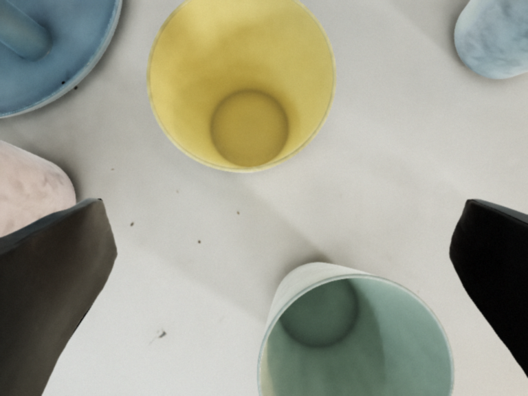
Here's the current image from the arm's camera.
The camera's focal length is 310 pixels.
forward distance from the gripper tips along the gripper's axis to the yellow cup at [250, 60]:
11.1 centimeters
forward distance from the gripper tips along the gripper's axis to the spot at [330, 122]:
12.8 centimeters
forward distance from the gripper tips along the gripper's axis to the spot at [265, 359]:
1.0 centimeters
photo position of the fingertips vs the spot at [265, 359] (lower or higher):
higher
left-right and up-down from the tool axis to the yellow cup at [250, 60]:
left 1.4 centimeters; up 4.0 centimeters
